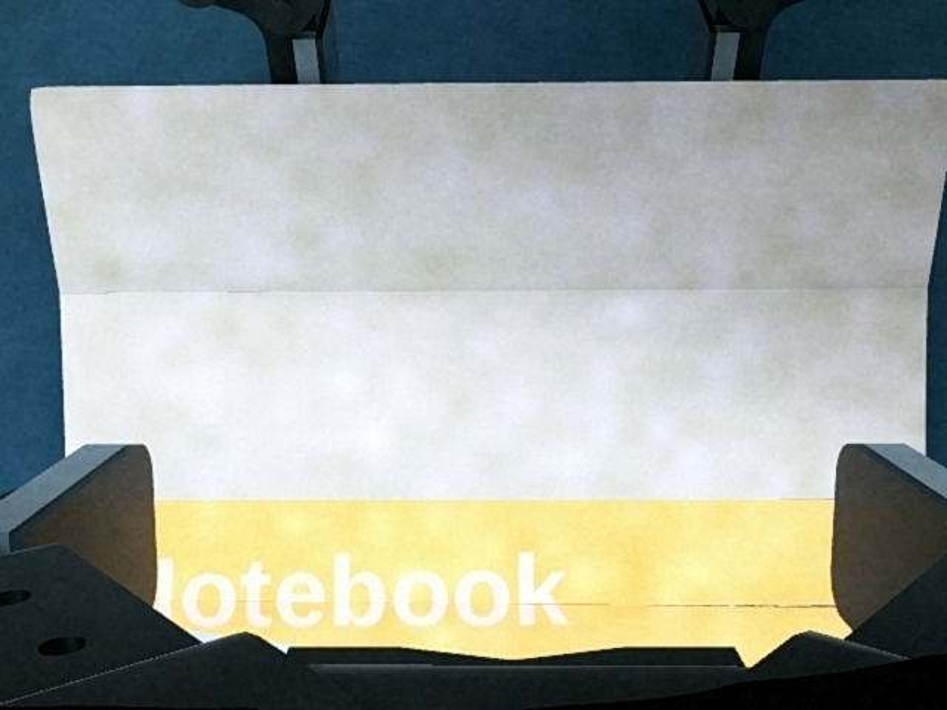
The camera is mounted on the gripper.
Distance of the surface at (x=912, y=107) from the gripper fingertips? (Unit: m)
0.160 m
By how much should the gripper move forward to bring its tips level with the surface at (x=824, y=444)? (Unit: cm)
11.8 cm
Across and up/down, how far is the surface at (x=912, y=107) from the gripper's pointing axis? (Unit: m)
0.097 m right, then 0.059 m up
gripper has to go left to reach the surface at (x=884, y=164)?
no
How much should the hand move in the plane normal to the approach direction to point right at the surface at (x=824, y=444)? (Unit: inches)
3.3 in right, then 0.8 in down
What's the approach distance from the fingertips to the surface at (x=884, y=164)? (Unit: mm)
115 mm
